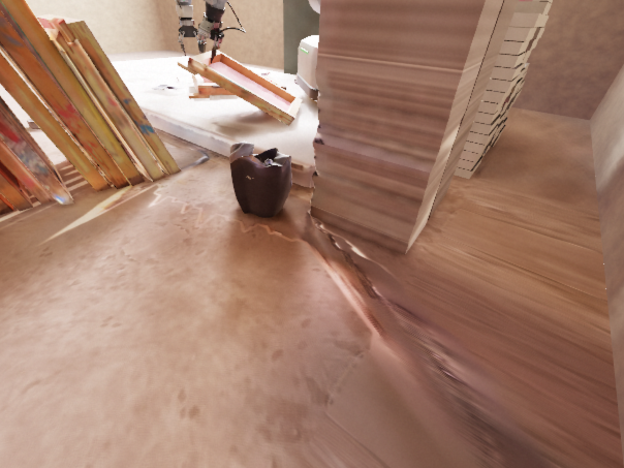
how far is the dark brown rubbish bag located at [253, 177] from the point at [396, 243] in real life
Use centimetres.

I'd say 36.0 centimeters.

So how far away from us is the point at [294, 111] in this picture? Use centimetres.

Looks like 121.0 centimeters.

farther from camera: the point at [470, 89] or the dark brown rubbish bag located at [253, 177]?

That's the dark brown rubbish bag located at [253, 177].

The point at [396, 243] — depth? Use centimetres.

The point at [396, 243] sits about 66.8 centimeters away.

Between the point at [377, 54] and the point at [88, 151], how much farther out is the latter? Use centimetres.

That's about 25.8 centimeters.

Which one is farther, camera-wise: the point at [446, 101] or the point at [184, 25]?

The point at [184, 25] sits farther back.

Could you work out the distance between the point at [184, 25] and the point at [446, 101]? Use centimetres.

Close to 146.4 centimeters.

